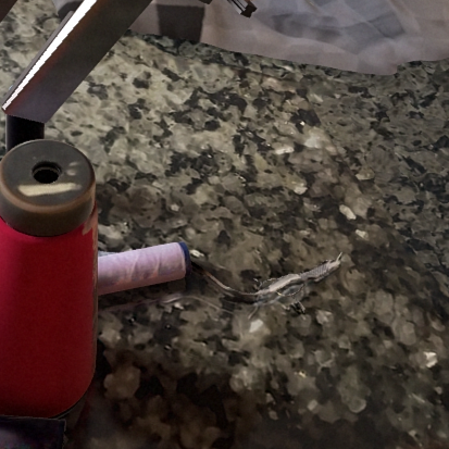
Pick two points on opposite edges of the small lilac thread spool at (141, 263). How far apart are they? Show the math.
Actual size: about 1.6 cm
Endpoints: (138, 249), (146, 285)
Size in pixels = sqrt((146 - 138)^2 + (285 - 249)^2) = 37 px
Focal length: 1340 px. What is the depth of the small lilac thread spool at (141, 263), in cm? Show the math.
Distance from the camera = focal length * actual size / size in pixels = 1340 * 1.6 / 37 = 57.9 cm
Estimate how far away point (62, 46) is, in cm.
53.1
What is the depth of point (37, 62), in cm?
53.6
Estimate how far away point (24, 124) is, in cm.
58.8
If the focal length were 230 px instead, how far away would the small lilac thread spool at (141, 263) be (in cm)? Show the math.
Distance from the camera = focal length * actual size / size in pixels = 230 * 1.6 / 37 = 9.9 cm
